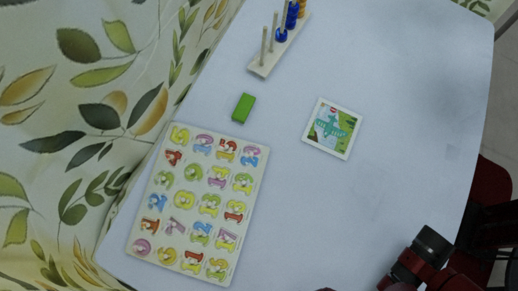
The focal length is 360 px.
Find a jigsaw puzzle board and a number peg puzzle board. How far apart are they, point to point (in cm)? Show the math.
Jigsaw puzzle board: at (345, 156), depth ≈ 69.0 cm
Number peg puzzle board: at (204, 186), depth ≈ 68.2 cm
Offset in the image plane ≈ 29.1 cm
Depth offset = 69.0 - 68.2 = 0.8 cm
Straight-line distance = sqrt(offset in the image plane^2 + depth offset^2) = sqrt(29.1^2 + 0.8^2) = 29.1 cm
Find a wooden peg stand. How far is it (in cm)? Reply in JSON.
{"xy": [256, 66], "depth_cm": 76.2}
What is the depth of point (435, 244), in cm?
49.0
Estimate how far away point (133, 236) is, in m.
0.652
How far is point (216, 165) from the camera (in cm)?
69.7
